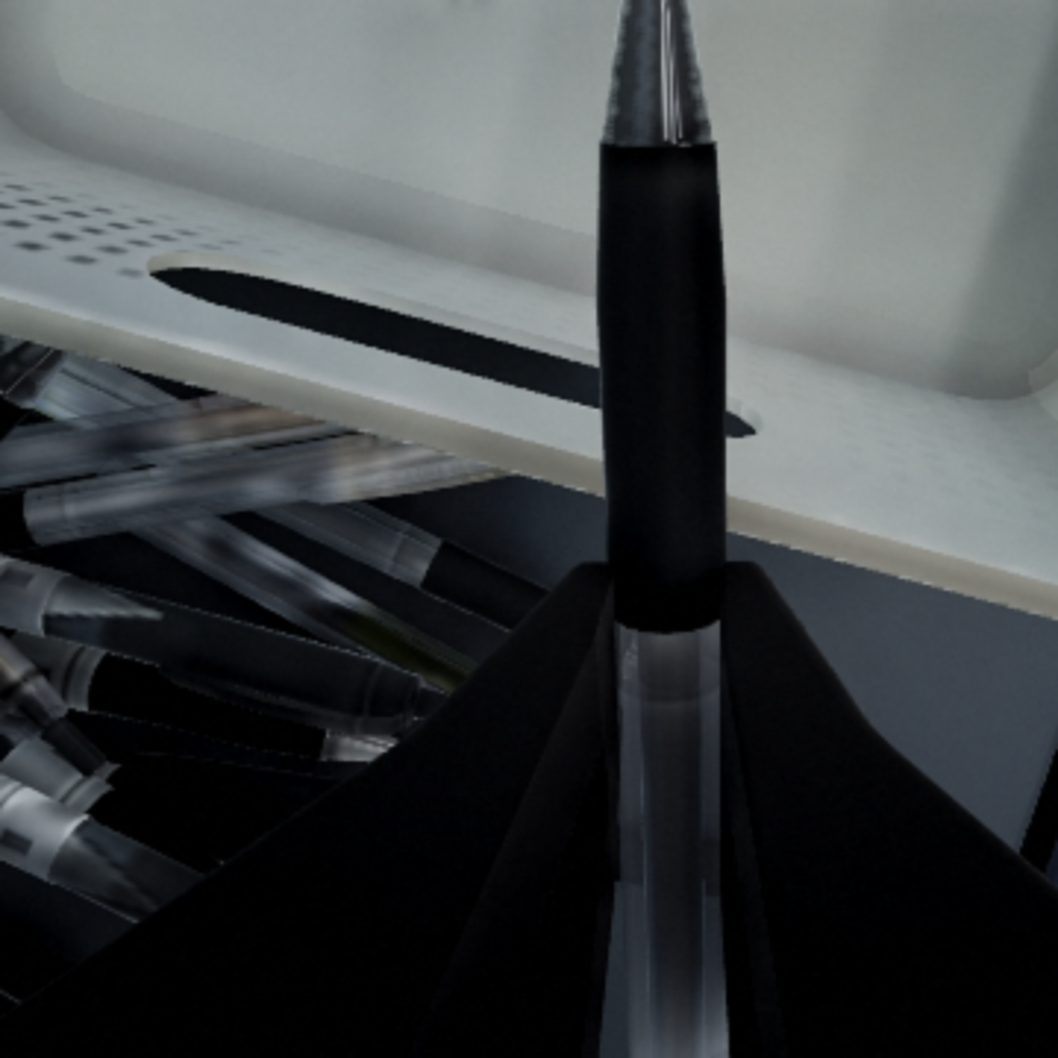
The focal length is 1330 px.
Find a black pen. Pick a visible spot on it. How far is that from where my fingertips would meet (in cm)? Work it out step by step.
Where the fingertips would meet: pixel (670, 625), depth ≈ 10.6 cm
Black pen: pixel (348, 697), depth ≈ 21.1 cm
Forward = object depth - fingertip depth = 21.1 - 10.6 = 10.5 cm
Right of the fingertips ≈ -5.5 cm
Down from the fingertips ≈ 1.9 cm
Straight-line distance = √(forward² + right² + down²) = √(10.5² + (-5.5)² + 1.9²) = 12.0 cm
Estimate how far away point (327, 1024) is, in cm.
4.6
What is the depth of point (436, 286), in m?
0.18
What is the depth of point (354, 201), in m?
0.20
